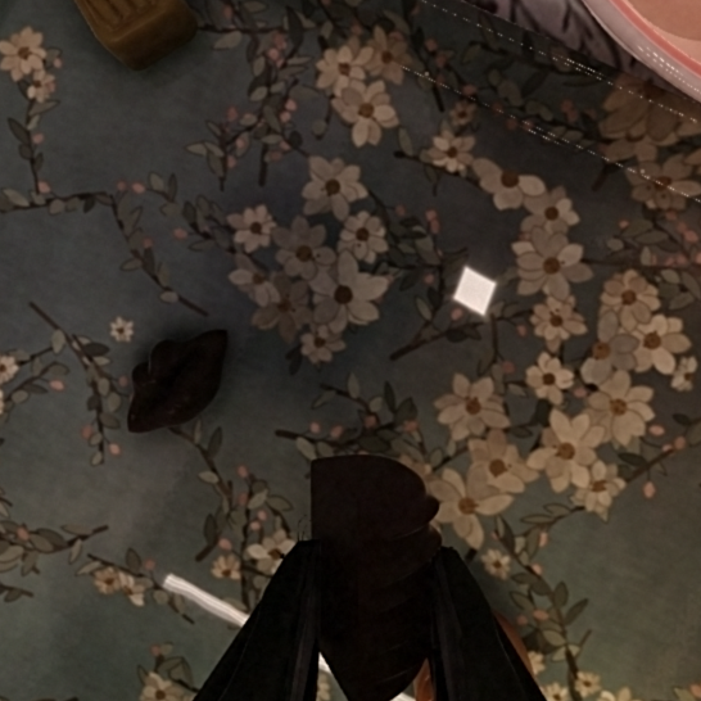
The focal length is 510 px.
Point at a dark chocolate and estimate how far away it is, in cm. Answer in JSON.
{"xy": [155, 398], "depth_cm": 12.5}
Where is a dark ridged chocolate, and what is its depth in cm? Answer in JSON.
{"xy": [362, 559], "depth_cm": 7.8}
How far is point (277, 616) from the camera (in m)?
0.072
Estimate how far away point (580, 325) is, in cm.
12.4
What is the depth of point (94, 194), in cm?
13.0
